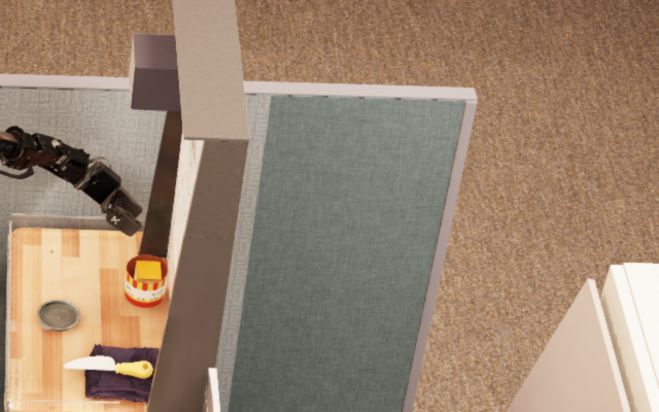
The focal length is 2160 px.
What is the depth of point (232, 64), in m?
2.932
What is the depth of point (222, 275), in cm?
297.8
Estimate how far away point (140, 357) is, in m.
3.209
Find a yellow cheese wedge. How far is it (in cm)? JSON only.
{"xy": [145, 268], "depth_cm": 328.8}
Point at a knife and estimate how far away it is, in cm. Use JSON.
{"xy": [94, 365], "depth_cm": 317.9}
